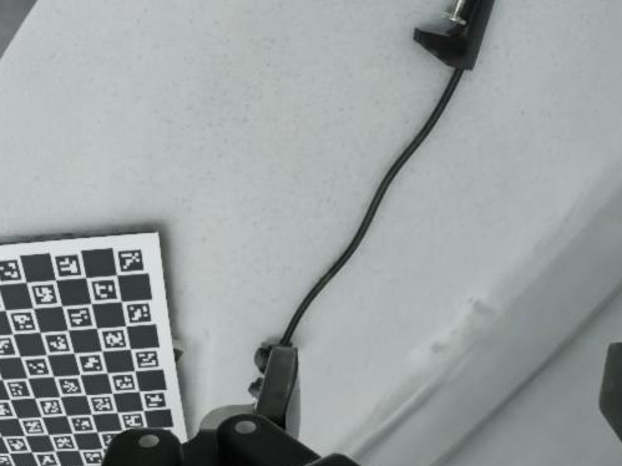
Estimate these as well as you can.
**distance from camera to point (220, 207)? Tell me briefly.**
Close to 562 millimetres.

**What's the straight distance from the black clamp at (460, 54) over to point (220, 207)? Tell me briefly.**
Around 263 millimetres, point to point.

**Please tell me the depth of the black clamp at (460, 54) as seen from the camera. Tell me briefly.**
Estimated at 518 millimetres.

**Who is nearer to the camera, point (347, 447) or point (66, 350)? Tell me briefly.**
It looks like point (66, 350) is nearer.

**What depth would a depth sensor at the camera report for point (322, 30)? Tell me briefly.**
502 millimetres or so.

